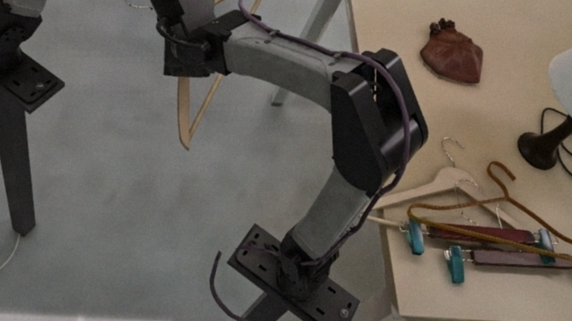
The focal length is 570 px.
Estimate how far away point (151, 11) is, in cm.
214.8
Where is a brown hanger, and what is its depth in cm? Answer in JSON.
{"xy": [454, 229], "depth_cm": 99.8}
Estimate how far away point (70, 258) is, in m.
1.54
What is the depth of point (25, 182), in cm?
132.6
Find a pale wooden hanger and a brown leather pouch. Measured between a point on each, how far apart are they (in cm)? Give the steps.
Pale wooden hanger: pixel (183, 120), depth ≈ 92.3 cm
Brown leather pouch: pixel (446, 44), depth ≈ 130.9 cm
Difference across the image ≈ 57.4 cm
Depth difference = 130.9 - 92.3 = 38.6 cm
Total distance = √(difference across the image² + depth difference²) = √(57.4² + 38.6²) = 69.2 cm
